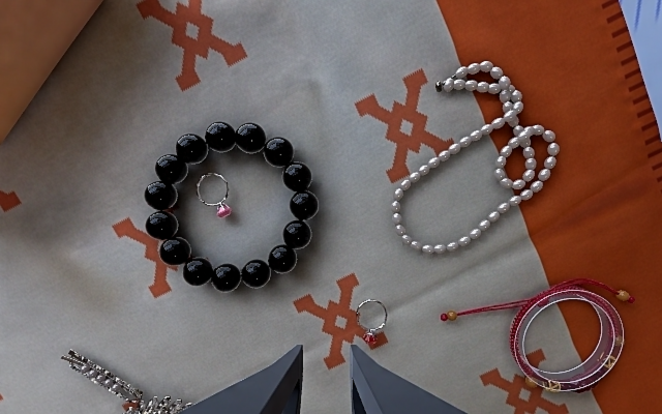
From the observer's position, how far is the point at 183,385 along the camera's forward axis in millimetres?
193

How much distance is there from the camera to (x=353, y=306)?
185 mm

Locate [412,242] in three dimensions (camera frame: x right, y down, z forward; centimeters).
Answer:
(4.5, 2.0, 17.6)

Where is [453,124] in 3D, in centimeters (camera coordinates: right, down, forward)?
(6.6, -4.4, 17.1)

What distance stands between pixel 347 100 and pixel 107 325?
19.0 cm

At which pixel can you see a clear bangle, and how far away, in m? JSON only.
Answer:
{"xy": [614, 344], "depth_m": 0.178}

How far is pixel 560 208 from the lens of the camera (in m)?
0.177

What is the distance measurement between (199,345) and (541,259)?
205mm

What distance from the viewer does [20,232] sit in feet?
0.592

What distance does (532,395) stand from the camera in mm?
193

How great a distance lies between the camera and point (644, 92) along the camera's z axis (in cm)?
16.8

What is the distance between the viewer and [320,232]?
0.179 m

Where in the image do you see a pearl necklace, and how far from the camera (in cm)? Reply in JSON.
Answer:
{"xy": [473, 68], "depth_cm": 16.2}

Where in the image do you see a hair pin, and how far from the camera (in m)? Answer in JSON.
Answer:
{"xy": [108, 384], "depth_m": 0.185}

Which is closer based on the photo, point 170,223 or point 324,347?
point 170,223

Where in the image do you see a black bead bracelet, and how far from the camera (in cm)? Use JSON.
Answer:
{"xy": [250, 139], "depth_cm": 15.7}

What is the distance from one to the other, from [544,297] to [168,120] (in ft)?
0.747

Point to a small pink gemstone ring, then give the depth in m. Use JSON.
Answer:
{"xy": [224, 209], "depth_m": 0.170}

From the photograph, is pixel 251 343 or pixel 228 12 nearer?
pixel 228 12

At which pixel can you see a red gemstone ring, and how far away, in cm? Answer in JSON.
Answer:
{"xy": [369, 335], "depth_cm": 18.2}

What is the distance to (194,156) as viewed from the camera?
160 mm
